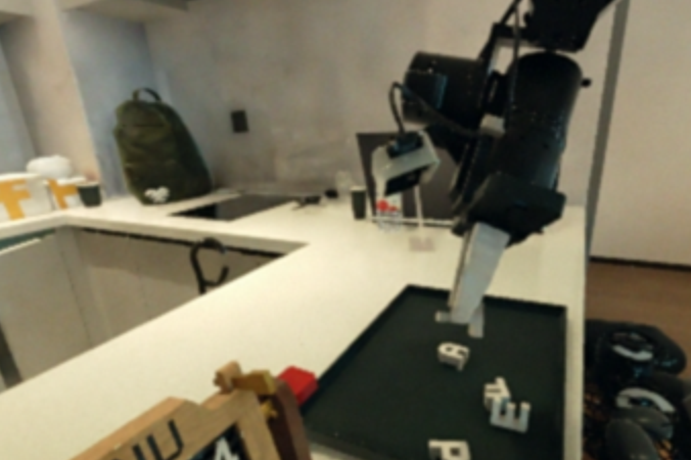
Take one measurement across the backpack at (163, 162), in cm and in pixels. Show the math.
True size ≈ 36.1 cm
Endpoints: (129, 192), (193, 137)
Size in pixels = √((193 − 129)² + (192 − 137)²) = 84 px
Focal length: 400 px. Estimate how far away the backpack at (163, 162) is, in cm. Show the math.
Depth = focal length × true size / size in pixels = 400 × 36.1 / 84 = 171.9 cm
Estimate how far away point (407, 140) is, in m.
0.260
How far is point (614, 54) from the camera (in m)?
1.060
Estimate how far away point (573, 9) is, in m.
0.252
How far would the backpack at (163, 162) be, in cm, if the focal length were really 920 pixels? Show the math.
Depth = focal length × true size / size in pixels = 920 × 36.1 / 84 = 395.4 cm
